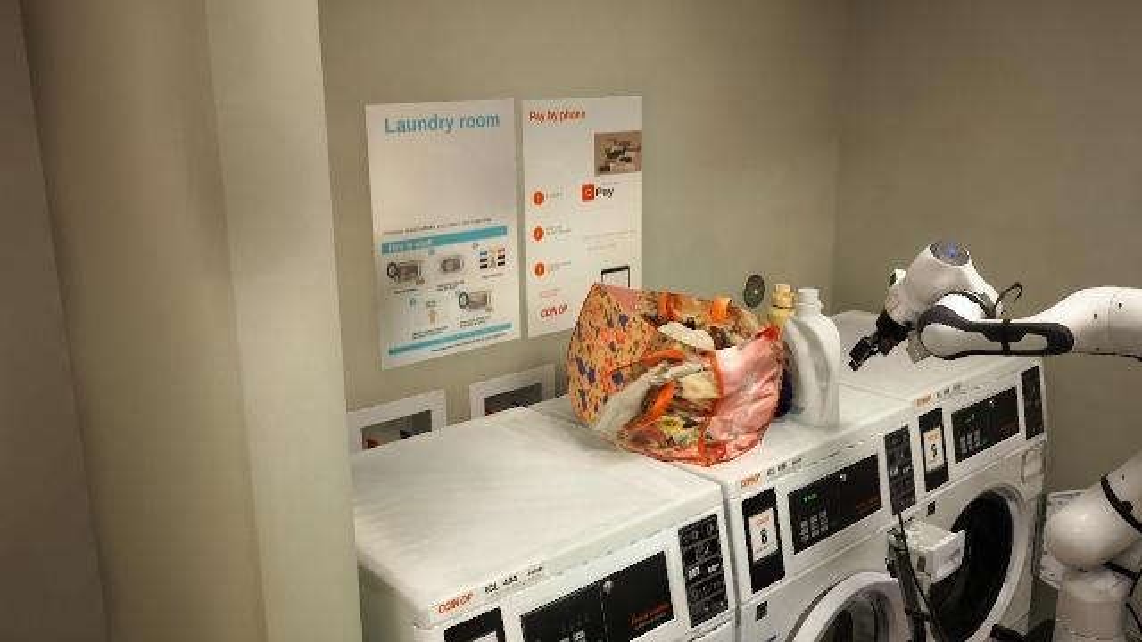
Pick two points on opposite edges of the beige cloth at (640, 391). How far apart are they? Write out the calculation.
Physical span ≈ 25.0 cm
Opposite edges: (590, 429), (685, 360)
Span in pixels = sqrt((685 - 590)^2 + (429 - 360)^2) = 117 px
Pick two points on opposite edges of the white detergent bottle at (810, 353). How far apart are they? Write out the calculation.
Physical span ≈ 27.2 cm
Opposite edges: (810, 305), (810, 426)
Span in pixels = 426 - 305 = 121 px
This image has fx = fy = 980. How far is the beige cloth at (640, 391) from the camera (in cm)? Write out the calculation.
Distance = focal length * physical span / span in pixels = 980 * 25.0 / 117 = 209.4 cm
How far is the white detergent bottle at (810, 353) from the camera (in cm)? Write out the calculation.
Distance = focal length * physical span / span in pixels = 980 * 27.2 / 121 = 220.3 cm
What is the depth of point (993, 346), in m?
1.68
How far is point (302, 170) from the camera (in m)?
1.24
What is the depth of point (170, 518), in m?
1.55
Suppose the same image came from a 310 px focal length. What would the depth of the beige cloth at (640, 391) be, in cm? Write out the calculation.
Distance = focal length * physical span / span in pixels = 310 * 25.0 / 117 = 66.2 cm
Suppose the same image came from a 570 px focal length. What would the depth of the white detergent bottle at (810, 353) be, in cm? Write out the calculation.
Distance = focal length * physical span / span in pixels = 570 * 27.2 / 121 = 128.1 cm
